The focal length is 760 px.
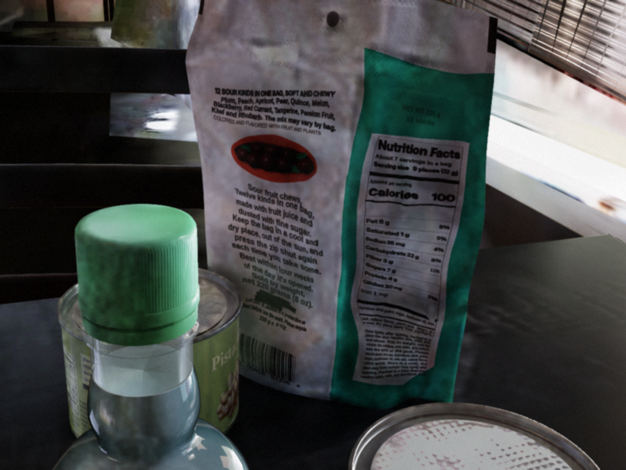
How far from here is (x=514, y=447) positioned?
0.272m

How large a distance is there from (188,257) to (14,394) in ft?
0.914

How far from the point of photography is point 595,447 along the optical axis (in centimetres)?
37.1

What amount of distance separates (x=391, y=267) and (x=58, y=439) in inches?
6.97

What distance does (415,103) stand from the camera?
1.065ft

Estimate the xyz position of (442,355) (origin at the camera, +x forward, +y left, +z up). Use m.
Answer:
(0.384, -0.065, -0.061)

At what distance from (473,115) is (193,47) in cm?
13.0

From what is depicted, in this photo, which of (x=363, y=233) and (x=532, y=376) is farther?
(x=532, y=376)

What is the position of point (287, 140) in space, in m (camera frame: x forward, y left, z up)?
(0.343, 0.012, 0.043)

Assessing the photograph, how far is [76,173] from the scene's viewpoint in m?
0.848

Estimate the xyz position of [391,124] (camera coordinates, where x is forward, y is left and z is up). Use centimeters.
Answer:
(32.4, -3.4, 4.7)

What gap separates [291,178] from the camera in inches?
13.80

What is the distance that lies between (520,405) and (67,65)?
2.073 ft

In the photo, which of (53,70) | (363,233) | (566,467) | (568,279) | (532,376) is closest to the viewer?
(566,467)

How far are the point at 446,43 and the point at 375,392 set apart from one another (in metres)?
0.176

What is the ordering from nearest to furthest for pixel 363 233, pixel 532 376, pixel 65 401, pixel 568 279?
1. pixel 363 233
2. pixel 65 401
3. pixel 532 376
4. pixel 568 279

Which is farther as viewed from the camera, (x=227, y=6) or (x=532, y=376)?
(x=532, y=376)

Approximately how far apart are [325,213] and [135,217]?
7.31 inches

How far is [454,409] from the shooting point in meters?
0.292

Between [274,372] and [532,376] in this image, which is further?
[532,376]

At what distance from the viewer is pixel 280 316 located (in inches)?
15.13

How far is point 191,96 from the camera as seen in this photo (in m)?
0.357

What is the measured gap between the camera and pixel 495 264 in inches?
22.56
